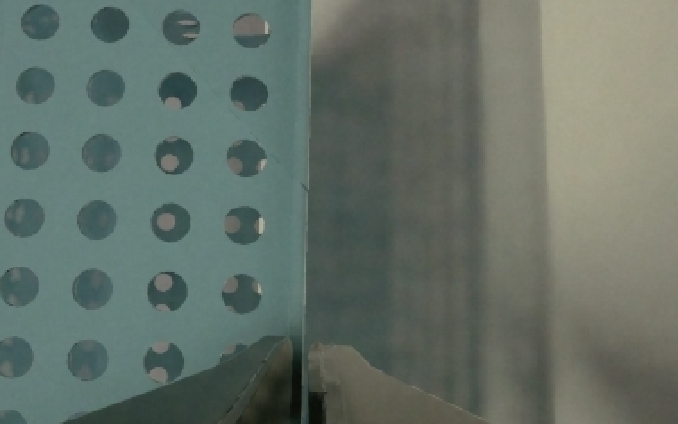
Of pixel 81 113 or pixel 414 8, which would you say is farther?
pixel 414 8

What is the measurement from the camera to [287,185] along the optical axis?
0.153 m

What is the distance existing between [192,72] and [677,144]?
103 mm

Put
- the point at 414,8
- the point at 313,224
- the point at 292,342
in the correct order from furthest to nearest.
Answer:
the point at 313,224 → the point at 414,8 → the point at 292,342

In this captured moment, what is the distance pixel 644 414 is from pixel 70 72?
0.142 metres

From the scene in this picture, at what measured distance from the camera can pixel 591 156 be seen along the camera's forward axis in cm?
15.7

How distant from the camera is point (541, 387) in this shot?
171 mm

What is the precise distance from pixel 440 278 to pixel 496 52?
0.071m

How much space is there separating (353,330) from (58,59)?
0.163 meters

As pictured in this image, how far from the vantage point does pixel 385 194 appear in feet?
0.844

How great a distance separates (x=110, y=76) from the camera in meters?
0.290

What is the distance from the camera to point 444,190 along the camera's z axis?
217mm

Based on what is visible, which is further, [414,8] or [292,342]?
[414,8]

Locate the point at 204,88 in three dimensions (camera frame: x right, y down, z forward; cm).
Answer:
(-3.0, -2.8, 15.5)

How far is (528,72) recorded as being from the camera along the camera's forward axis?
7.07 inches

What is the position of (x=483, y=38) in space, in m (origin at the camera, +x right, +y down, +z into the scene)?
(0.042, -0.051, 0.200)

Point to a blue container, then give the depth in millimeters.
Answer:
(88, 212), 270 millimeters

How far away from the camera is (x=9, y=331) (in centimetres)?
15.0
